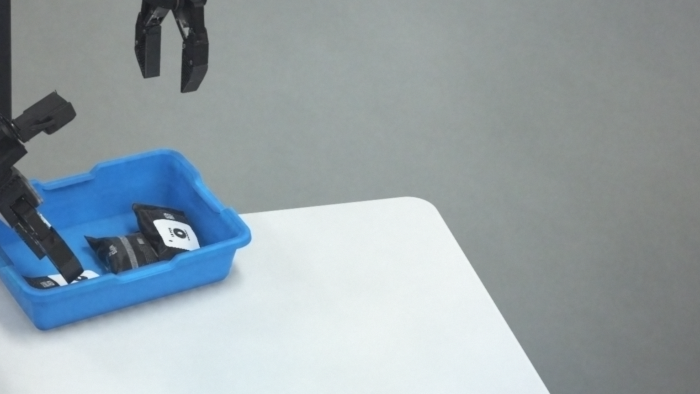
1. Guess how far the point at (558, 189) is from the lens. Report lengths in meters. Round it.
About 4.5 meters.
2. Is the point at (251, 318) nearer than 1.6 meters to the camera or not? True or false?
false
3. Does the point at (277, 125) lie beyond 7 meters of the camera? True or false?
false
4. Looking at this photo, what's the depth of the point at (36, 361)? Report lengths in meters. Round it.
Its depth is about 2.6 meters.
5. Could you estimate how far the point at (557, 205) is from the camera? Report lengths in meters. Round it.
Around 4.4 meters.
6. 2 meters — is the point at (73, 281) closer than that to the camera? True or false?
false
